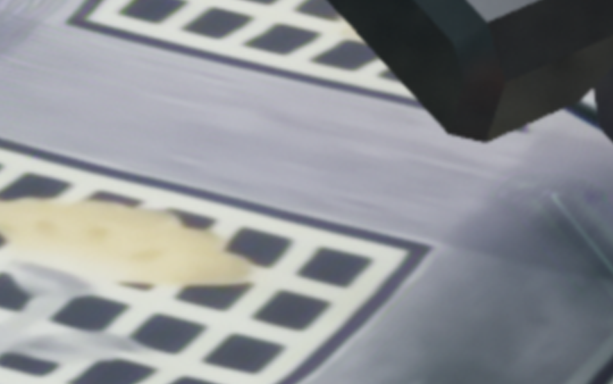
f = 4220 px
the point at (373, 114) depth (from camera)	103.4 cm.
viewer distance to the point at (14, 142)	102.8 cm.
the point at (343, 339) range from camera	95.3 cm.
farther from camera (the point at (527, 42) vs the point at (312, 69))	The point at (312, 69).
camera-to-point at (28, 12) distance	108.1 cm.
